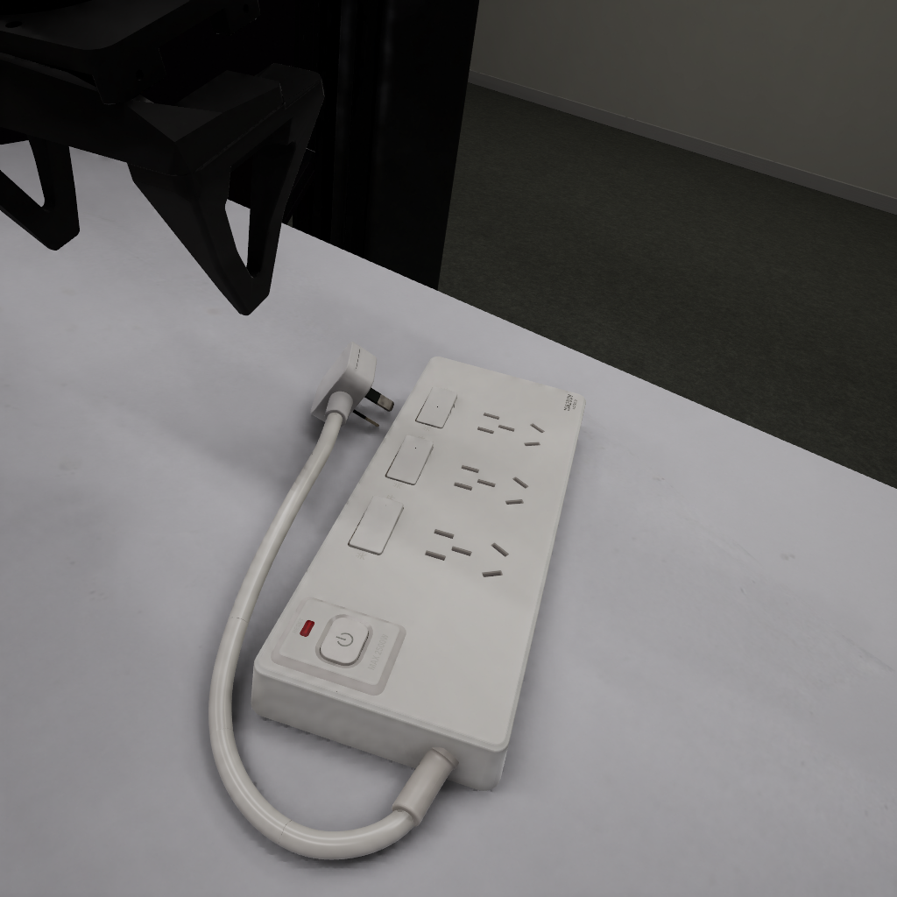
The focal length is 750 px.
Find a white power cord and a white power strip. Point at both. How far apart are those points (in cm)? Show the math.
White power cord: at (379, 835), depth: about 22.3 cm
White power strip: at (441, 653), depth: about 25.8 cm
Gap across the image: about 4.8 cm
Depth gap = 25.8 - 22.3 = 3.5 cm
Distance = sqrt(gap across the image^2 + depth gap^2) = sqrt(4.8^2 + 3.5^2) = 5.9 cm
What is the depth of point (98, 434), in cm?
36.2
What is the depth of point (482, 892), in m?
0.22
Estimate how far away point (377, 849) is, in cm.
22.3
